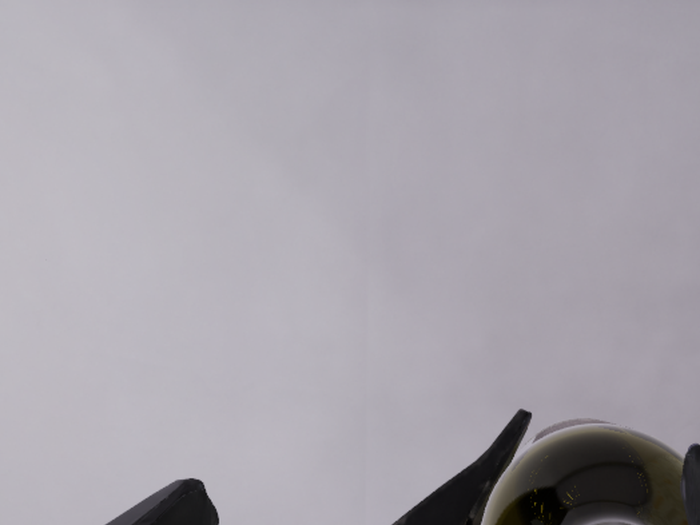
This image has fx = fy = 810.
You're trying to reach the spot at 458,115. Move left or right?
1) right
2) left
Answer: 1
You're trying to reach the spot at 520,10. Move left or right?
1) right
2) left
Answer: 1
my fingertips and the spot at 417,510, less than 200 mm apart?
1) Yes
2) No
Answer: 1
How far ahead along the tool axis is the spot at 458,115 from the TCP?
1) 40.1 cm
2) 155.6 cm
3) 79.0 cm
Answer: 1
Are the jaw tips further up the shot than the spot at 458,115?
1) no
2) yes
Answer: 1
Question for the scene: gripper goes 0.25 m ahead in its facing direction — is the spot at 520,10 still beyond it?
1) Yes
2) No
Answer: 1
